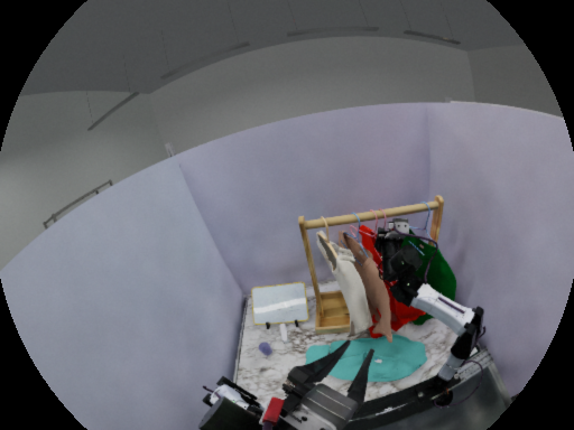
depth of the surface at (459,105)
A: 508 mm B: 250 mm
A
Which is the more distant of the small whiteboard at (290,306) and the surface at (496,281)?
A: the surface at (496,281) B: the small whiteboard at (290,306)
B
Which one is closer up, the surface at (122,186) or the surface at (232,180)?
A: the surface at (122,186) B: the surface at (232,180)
A
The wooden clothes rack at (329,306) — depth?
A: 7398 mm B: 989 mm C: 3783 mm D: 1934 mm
B
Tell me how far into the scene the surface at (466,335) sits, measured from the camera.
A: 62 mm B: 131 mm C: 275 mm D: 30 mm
C
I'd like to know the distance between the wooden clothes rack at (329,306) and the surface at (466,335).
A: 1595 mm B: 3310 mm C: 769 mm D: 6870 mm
C
